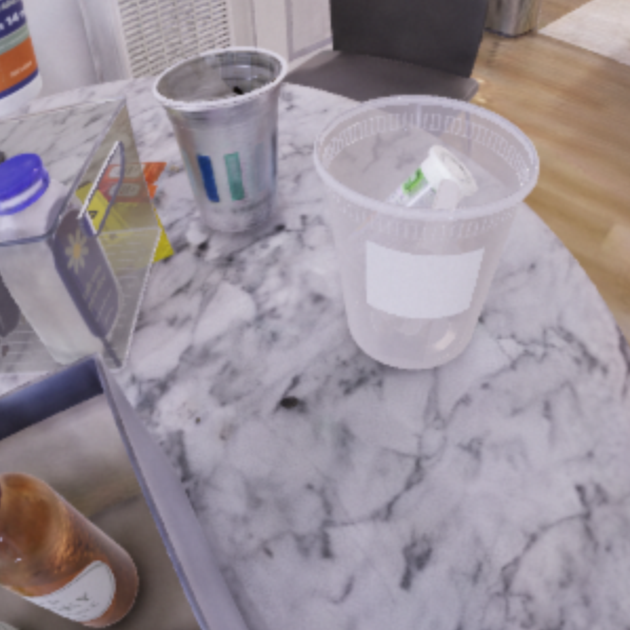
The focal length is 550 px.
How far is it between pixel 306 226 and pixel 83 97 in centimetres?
43.7

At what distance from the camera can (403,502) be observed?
0.290 metres

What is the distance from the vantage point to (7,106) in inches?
10.98

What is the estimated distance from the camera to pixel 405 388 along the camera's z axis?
33.9 cm

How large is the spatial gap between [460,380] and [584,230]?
1426 mm

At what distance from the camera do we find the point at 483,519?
0.278 meters

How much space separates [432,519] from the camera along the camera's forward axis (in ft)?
0.923

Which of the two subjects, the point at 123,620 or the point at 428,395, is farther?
the point at 428,395

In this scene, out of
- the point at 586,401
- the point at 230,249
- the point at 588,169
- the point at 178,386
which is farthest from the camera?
the point at 588,169

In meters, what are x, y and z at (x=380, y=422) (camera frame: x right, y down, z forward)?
(0.038, 0.064, 0.324)

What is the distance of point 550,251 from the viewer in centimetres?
41.2

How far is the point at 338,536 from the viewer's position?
0.280 meters

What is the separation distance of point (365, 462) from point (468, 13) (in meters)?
1.193

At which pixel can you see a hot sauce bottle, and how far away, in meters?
(24, 519), 0.185 meters

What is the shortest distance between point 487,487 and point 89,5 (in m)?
1.405

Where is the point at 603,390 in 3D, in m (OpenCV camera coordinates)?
(0.187, 0.048, 0.324)

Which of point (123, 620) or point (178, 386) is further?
point (178, 386)

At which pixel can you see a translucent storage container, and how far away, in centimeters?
[422,262], 26.4 centimeters

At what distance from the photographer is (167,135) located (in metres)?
0.567
